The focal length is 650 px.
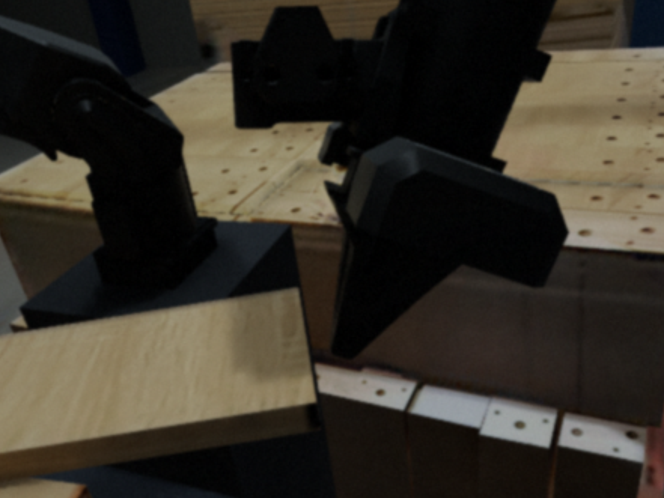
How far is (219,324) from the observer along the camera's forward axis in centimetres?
30.8

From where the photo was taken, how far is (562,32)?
1636 mm

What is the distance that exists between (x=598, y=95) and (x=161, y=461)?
1.008 metres

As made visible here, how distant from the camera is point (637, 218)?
2.646 ft

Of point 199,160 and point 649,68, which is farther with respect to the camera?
point 649,68

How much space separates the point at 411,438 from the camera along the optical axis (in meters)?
0.936

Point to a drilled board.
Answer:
(652, 167)

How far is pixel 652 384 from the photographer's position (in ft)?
2.663

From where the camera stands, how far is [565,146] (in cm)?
98.7

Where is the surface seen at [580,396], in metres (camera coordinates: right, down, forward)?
(0.329, 0.197, 0.864)

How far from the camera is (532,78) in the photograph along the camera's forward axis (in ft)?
0.818

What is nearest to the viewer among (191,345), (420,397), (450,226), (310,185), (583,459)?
(450,226)

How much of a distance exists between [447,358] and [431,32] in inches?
28.93

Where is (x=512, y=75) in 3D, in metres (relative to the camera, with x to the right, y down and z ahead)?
(0.067, -0.064, 0.250)

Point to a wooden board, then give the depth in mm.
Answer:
(157, 354), 292 mm

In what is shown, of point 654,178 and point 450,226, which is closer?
point 450,226

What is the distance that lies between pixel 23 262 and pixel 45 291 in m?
0.901

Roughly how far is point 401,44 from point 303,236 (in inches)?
27.35

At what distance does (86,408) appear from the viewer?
0.863ft
